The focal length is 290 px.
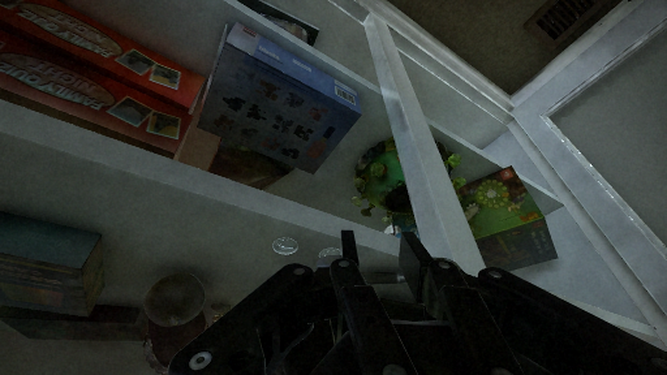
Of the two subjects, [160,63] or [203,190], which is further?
[160,63]

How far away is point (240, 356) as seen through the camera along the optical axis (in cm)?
7.5

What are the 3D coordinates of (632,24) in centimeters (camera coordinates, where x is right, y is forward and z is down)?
(66.0, 63.6, -36.1)

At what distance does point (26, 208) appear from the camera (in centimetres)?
18.4

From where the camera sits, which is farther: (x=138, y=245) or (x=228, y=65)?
(x=228, y=65)

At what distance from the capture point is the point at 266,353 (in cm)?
9.7

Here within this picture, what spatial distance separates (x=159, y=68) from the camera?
37.6 cm

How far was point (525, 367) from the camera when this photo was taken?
0.249ft

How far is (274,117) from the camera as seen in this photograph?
0.40 meters

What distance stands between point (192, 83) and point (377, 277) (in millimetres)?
351

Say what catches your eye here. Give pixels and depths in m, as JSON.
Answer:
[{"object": "blue box", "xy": [298, 126], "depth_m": 0.412}, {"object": "clear round disc", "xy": [287, 245], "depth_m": 0.212}]

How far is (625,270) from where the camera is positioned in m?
0.54

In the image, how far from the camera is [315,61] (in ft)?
1.33

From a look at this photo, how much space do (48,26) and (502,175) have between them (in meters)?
0.71

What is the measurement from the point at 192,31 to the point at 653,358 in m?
0.47

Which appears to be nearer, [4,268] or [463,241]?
[4,268]

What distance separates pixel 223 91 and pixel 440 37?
2.132 feet

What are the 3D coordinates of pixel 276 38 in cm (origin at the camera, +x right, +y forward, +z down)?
(-7.5, 38.0, -19.7)
